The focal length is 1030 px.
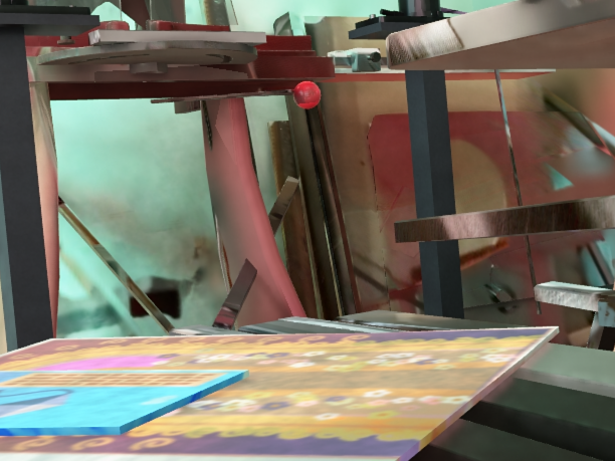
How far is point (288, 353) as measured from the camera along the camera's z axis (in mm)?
504

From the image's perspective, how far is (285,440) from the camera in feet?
1.101

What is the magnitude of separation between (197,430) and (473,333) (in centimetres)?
19.5

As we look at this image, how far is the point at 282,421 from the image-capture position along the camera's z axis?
0.363 meters

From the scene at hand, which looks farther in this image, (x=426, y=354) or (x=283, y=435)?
(x=426, y=354)

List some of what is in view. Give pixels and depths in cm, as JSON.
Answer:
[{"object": "red ball knob", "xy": [303, 92], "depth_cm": 154.6}, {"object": "white measuring stop block", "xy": [366, 60], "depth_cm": 173.7}, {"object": "printed poster", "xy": [321, 401], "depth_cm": 38.9}]

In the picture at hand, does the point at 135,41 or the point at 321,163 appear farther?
the point at 321,163

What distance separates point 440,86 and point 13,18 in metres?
0.633

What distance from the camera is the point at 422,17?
1472 millimetres

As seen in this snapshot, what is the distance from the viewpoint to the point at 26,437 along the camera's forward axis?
1.226 feet

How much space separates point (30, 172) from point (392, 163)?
3.461 feet

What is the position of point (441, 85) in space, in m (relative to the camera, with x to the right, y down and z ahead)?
(0.199, -0.214, 1.509)

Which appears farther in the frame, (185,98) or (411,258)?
(411,258)

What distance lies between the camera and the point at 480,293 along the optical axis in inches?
84.60

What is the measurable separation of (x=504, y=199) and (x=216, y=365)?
181.2 centimetres

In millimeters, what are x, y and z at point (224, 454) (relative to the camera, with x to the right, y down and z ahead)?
(-26, 71, 325)

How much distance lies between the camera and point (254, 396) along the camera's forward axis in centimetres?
40.9

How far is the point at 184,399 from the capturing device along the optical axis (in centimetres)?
40.3
